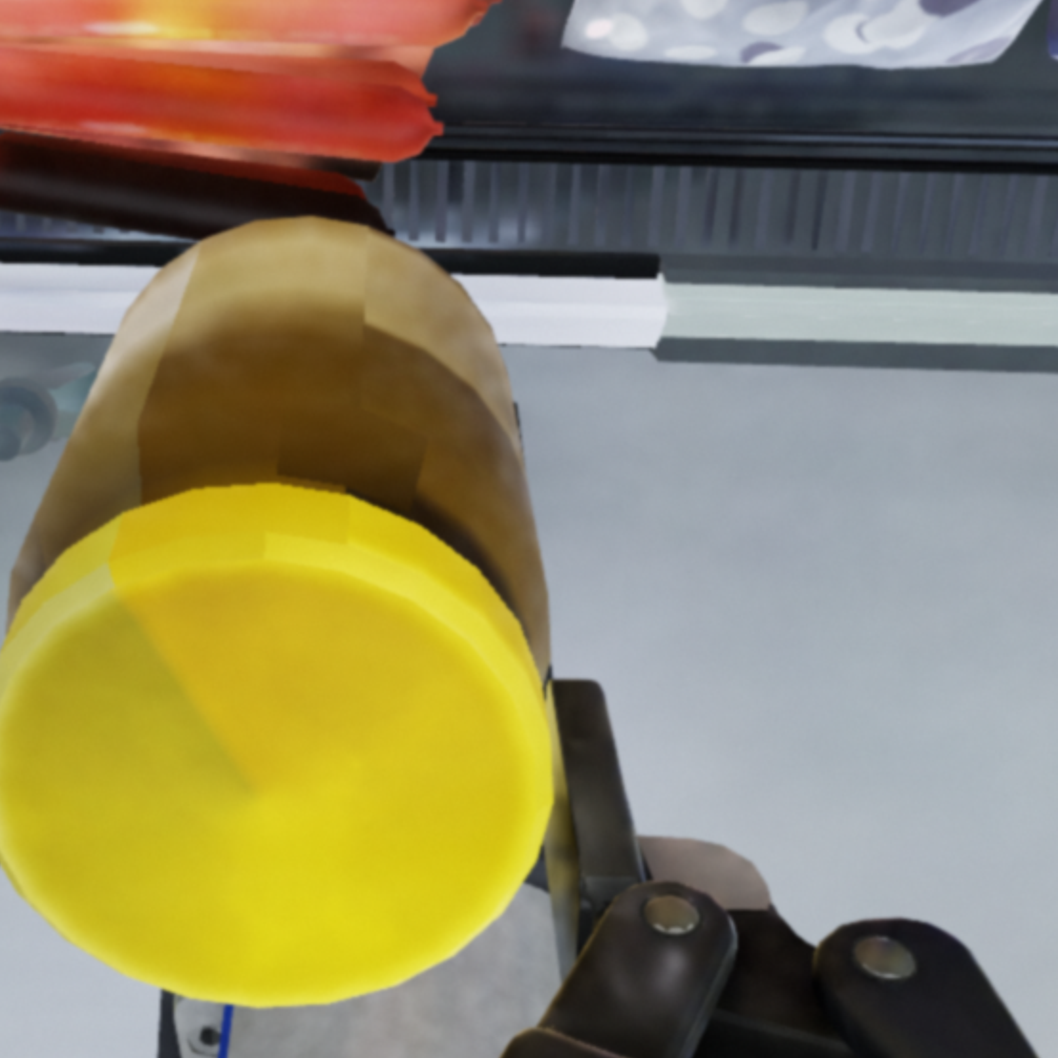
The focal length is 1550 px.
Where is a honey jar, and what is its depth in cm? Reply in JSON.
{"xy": [293, 396], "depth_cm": 18.0}
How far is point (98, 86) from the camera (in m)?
0.54
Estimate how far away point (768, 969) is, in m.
0.14
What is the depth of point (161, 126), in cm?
54.1
